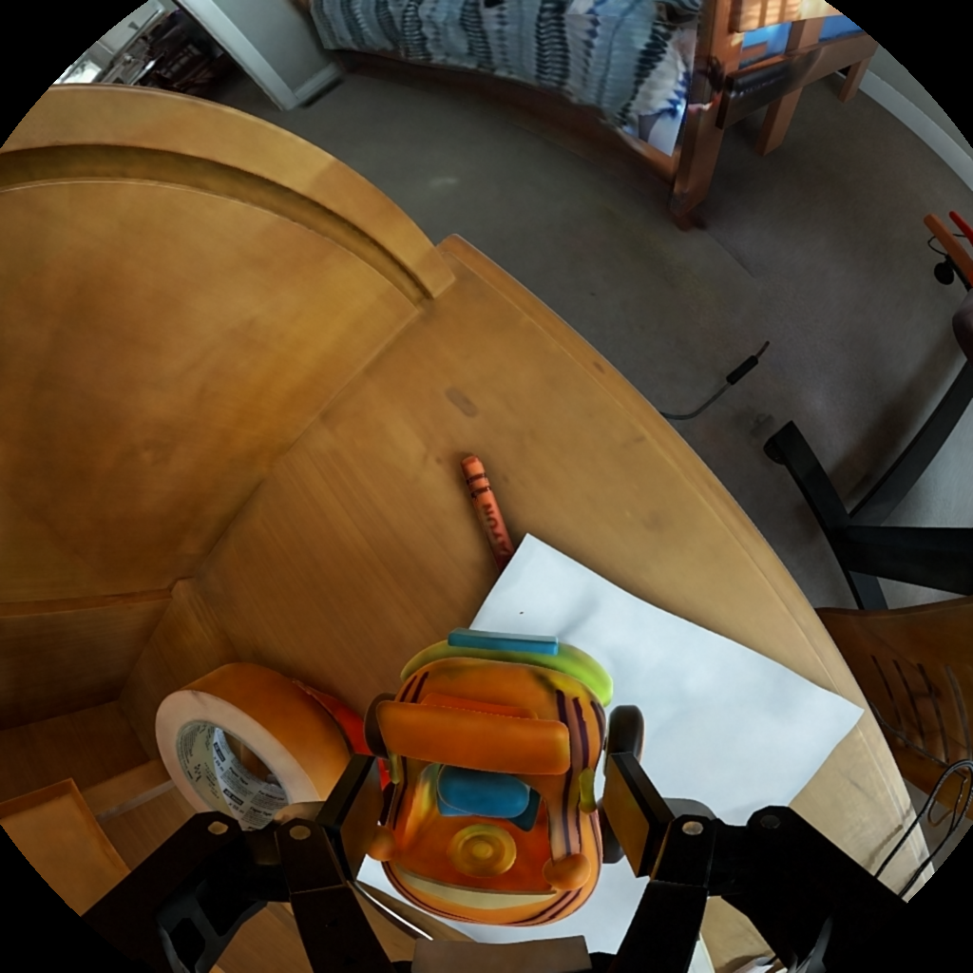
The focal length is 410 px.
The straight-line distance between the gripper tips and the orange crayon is 4.9 inches.
